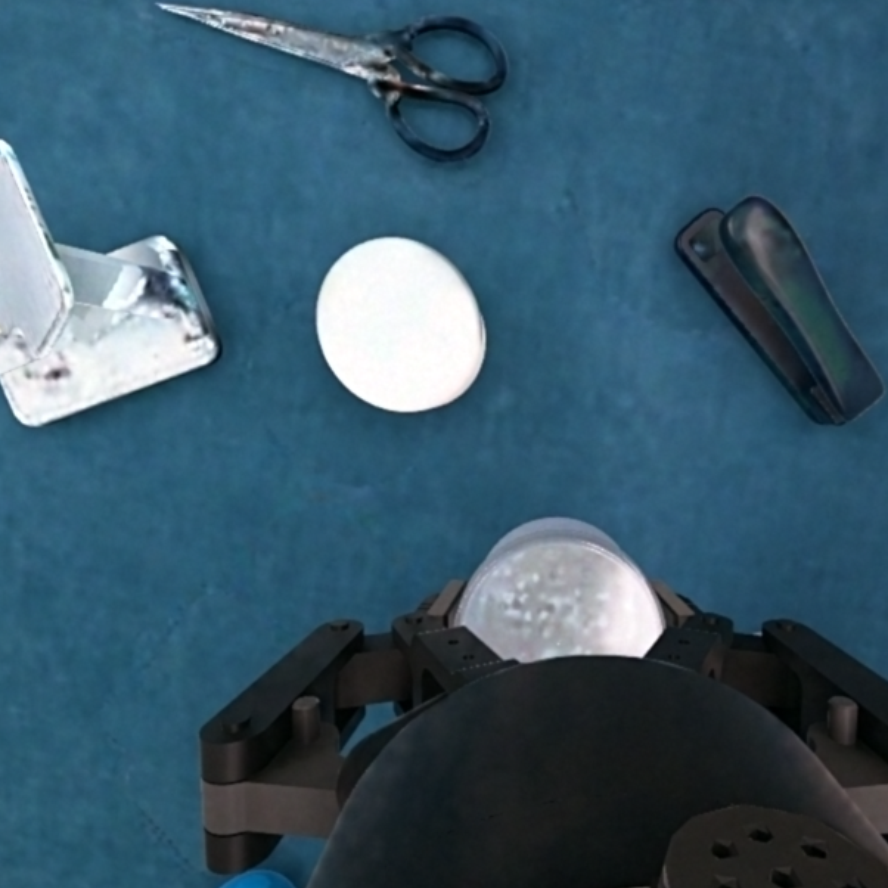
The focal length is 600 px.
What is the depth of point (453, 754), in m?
0.062
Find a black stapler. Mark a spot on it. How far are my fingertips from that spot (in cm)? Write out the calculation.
Where the fingertips would meet: at (555, 609), depth ≈ 20.5 cm
Black stapler: at (775, 304), depth ≈ 25.9 cm
Ahead = object depth − fingertip depth = 25.9 − 20.5 = 5.4 cm
Right of the fingertips ≈ 9.8 cm
Down from the fingertips ≈ -11.8 cm
Distance = √(ahead² + right² + down²) = √(5.4² + 9.8² + (-11.8)²) = 16.3 cm
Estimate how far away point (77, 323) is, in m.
0.293
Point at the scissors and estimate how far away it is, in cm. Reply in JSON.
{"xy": [356, 59], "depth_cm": 28.5}
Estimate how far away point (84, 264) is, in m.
0.239
